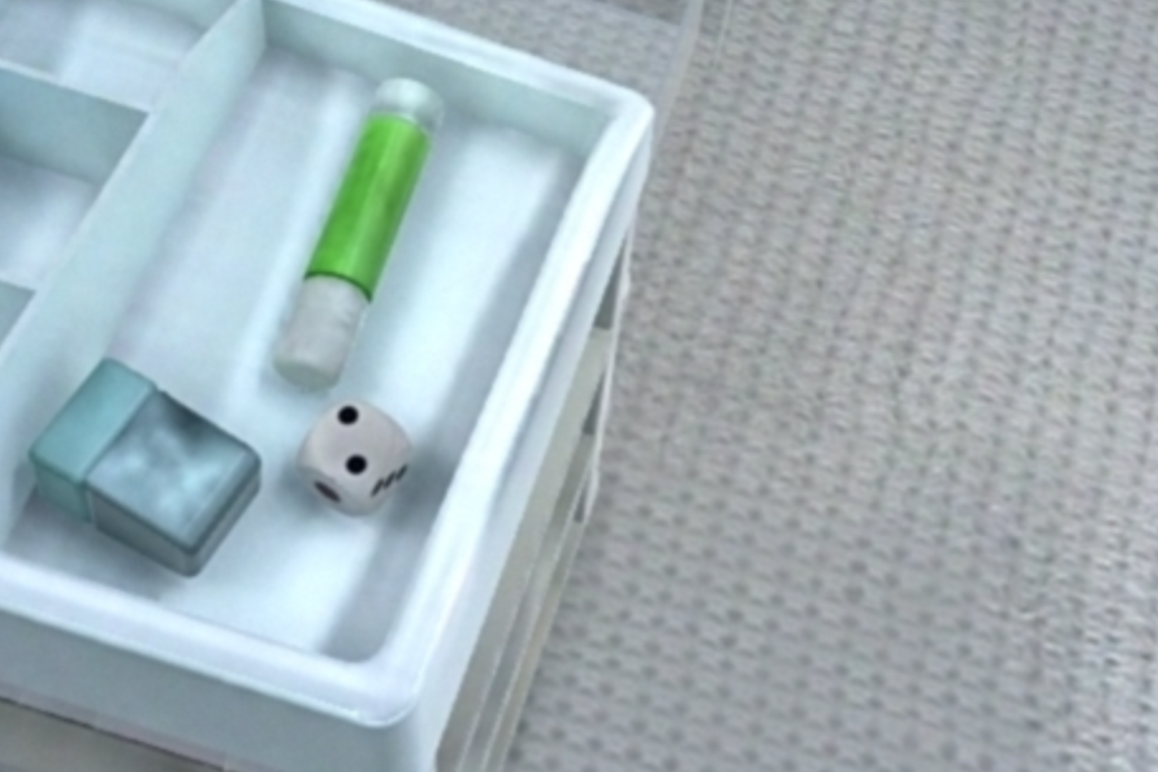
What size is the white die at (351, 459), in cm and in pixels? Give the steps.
Real span ~ 2.2 cm
Endpoints: (323, 502), (383, 412)
Span in the image = sqrt((383 - 323)**2 + (502 - 412)**2) = 108 px
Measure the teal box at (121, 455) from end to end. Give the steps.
Real span ~ 3.8 cm
Endpoints: (58, 413), (230, 528)
Span in the image = sqrt((230 - 58)**2 + (528 - 413)**2) = 207 px
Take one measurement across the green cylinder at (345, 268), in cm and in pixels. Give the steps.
Real span ~ 7.1 cm
Endpoints: (299, 388), (418, 81)
Span in the image = sqrt((418 - 299)**2 + (388 - 81)**2) = 329 px
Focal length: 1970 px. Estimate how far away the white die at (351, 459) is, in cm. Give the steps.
Distance = focal length * real span / span in the image = 1970 * 2.2 / 108 = 40.1 cm
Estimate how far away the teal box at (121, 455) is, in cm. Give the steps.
Distance = focal length * real span / span in the image = 1970 * 3.8 / 207 = 36.2 cm
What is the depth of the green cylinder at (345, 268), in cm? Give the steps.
Distance = focal length * real span / span in the image = 1970 * 7.1 / 329 = 42.5 cm
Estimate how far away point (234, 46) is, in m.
0.42
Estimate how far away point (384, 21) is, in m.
0.43
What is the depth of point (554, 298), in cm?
37.2
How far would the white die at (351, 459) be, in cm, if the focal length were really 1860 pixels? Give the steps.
Distance = focal length * real span / span in the image = 1860 * 2.2 / 108 = 37.9 cm
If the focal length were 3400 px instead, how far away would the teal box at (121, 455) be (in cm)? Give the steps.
Distance = focal length * real span / span in the image = 3400 * 3.8 / 207 = 62.4 cm
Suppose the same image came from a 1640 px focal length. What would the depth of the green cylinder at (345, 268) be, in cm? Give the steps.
Distance = focal length * real span / span in the image = 1640 * 7.1 / 329 = 35.4 cm
